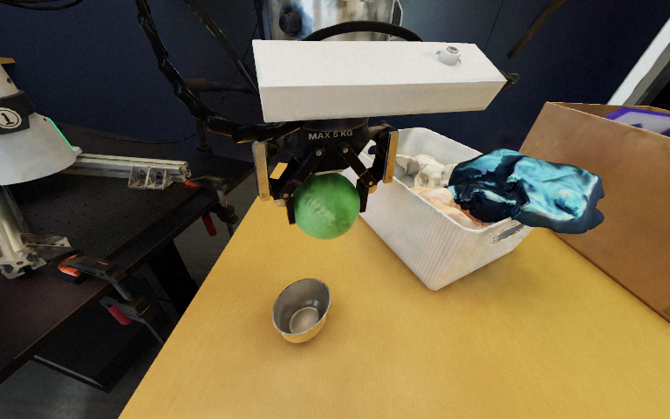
what depth is the blue cloth at (x=576, y=193) at Answer: Depth: 33.4 centimeters.
How much distance separates the camera from point (x=84, y=305)? Answer: Approximately 34.0 centimeters.
The blue cloth at (x=576, y=193) to the metal container at (x=301, y=300), how far? Answer: About 43.8 centimeters, straight-line.
